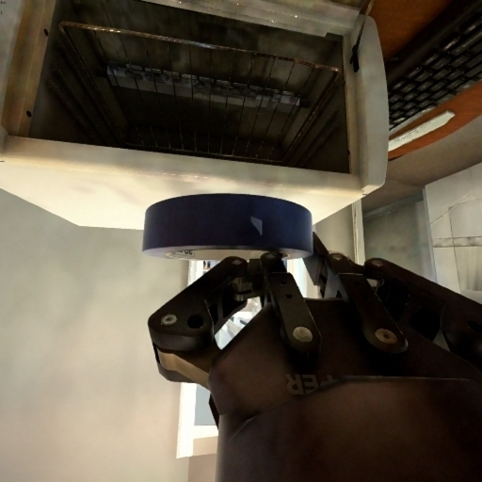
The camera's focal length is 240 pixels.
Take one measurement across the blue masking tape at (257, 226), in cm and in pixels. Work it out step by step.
Actual size ≈ 9.1 cm
Edges: (144, 227), (312, 227)
Apparent size = 312 − 144 = 168 px
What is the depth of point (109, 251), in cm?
162.5
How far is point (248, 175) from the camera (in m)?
0.191
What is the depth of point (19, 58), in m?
0.178
